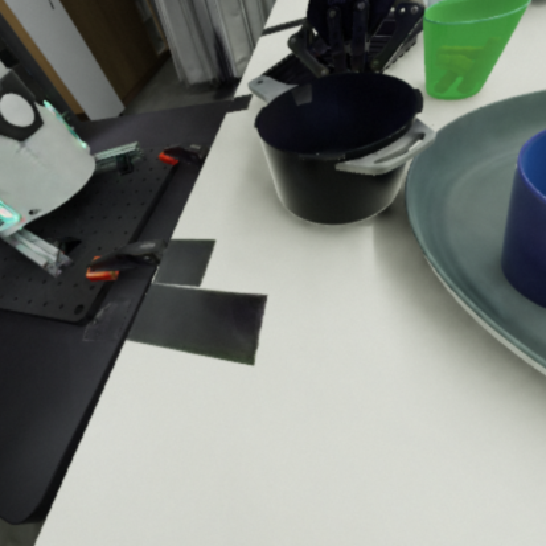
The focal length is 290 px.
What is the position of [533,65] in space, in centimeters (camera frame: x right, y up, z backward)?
(27.5, 22.7, -31.2)

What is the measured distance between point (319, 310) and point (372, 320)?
0.109 ft

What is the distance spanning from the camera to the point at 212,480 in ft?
0.59

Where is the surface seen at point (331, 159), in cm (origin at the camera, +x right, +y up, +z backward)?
(3.5, 7.4, -17.7)

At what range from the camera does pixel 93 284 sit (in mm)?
303

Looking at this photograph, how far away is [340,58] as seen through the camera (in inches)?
10.55

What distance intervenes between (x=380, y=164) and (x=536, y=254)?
82 mm

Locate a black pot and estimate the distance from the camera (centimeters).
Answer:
(331, 124), 26.9 centimeters

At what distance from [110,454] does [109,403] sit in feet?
0.09

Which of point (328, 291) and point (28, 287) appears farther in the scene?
point (28, 287)

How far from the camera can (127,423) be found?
0.20m

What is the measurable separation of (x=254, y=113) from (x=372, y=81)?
0.20 meters

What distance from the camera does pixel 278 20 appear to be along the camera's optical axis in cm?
58.1

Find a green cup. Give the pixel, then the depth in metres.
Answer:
(493, 19), 0.230 metres

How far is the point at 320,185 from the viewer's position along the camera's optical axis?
203 millimetres

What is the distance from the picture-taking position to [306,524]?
0.17m

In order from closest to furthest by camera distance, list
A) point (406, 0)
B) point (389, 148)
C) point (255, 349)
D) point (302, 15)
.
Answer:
point (389, 148), point (255, 349), point (406, 0), point (302, 15)

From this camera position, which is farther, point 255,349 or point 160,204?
point 160,204

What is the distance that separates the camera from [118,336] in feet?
0.92
